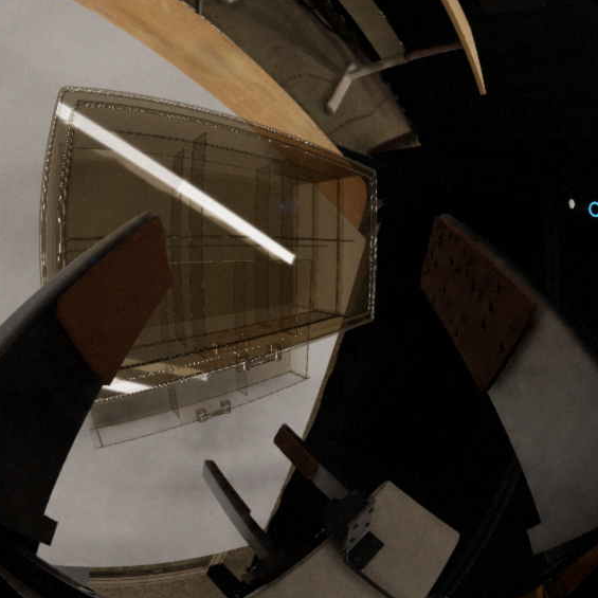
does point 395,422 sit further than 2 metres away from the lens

No.

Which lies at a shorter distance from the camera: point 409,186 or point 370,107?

Point 409,186.

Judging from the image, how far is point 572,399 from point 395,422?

1.240 metres.

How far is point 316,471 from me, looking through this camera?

0.203 metres.

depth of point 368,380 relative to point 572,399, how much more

1.237 metres.

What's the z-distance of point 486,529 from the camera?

0.491 metres.

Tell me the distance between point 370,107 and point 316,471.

1.828 metres.

